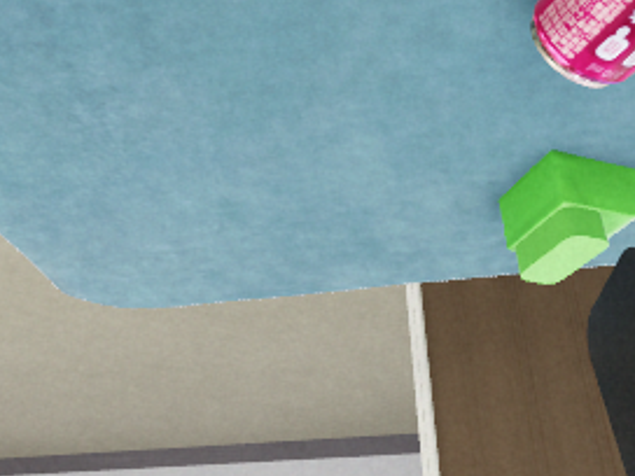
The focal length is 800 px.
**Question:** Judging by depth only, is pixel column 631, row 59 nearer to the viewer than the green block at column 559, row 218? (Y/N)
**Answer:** Y

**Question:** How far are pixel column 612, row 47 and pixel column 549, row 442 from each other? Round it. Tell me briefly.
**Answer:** That's roughly 1.0 m.

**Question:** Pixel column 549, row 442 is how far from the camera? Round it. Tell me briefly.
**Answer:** The camera is 1.2 m from pixel column 549, row 442.

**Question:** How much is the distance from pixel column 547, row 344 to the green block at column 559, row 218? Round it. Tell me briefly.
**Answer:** I'd say 0.9 m.

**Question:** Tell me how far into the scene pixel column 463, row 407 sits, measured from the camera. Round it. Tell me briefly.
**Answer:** Roughly 1.3 m.

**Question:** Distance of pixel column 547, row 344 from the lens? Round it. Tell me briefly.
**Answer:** It's roughly 1.3 m from the lens.

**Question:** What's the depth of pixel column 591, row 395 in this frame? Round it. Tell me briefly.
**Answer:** Pixel column 591, row 395 sits about 1.2 m away.

